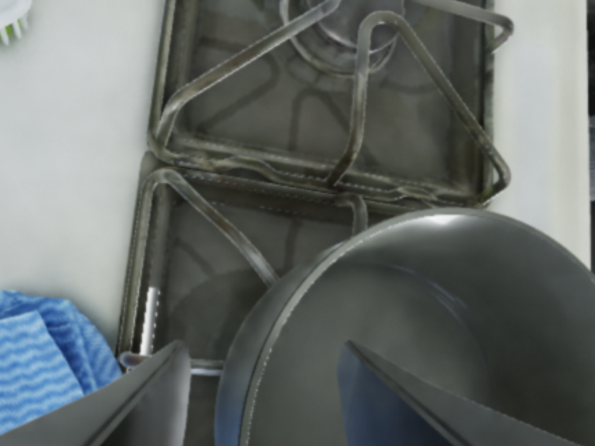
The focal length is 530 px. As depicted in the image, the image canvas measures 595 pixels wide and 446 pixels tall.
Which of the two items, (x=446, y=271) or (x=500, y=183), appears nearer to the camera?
(x=446, y=271)

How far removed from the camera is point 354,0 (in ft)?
1.076

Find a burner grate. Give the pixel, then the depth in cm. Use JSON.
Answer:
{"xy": [153, 136], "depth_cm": 27.5}

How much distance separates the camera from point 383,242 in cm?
24.2

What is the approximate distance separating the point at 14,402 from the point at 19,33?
0.602ft

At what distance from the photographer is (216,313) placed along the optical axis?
0.298 m

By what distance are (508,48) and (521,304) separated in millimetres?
213

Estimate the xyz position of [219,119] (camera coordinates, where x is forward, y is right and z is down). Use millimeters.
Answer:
(318, -48, -63)

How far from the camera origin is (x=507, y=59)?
38.4cm

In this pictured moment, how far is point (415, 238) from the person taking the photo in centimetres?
23.5

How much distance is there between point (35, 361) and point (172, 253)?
0.092 m

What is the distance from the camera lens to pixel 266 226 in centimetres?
31.8

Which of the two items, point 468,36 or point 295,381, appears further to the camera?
point 468,36

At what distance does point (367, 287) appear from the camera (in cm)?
26.8

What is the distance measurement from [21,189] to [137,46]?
0.101 m

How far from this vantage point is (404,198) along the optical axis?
1.090 ft

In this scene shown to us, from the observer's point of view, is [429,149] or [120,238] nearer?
[120,238]

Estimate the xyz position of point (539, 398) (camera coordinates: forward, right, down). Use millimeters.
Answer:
(261, 115, 84)
